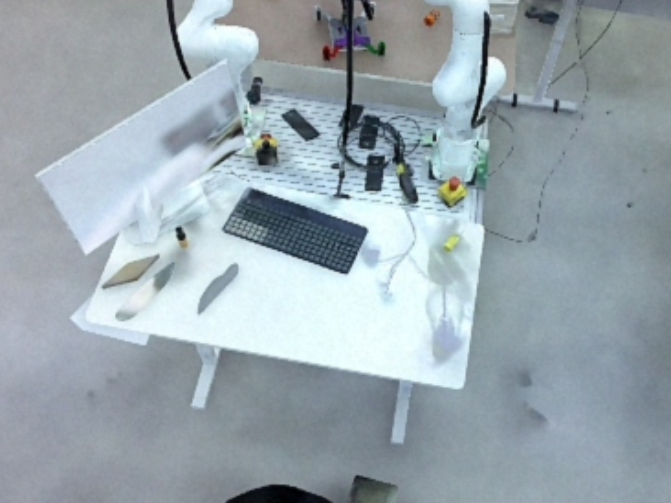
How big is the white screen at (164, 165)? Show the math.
True span: about 60.9 cm
Edges: (66, 227), (241, 119)
Span in the image = sqrt((241 - 66)^2 + (227 - 119)^2) = 206 px
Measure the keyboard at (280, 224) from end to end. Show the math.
True span: about 42.2 cm
Edges: (234, 209), (357, 251)
Span in the image = sqrt((357 - 234)^2 + (251 - 209)^2) = 130 px
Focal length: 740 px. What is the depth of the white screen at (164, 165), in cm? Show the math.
Distance = focal length * true span / span in the image = 740 * 60.9 / 206 = 218.8 cm
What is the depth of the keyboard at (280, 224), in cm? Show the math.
Distance = focal length * true span / span in the image = 740 * 42.2 / 130 = 240.2 cm
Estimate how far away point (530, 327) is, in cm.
324.9
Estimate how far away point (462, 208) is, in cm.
258.6
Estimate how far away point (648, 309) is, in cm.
335.6
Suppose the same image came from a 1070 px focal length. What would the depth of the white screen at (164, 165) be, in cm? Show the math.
Distance = focal length * true span / span in the image = 1070 * 60.9 / 206 = 316.3 cm
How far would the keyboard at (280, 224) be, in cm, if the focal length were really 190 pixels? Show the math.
Distance = focal length * true span / span in the image = 190 * 42.2 / 130 = 61.7 cm
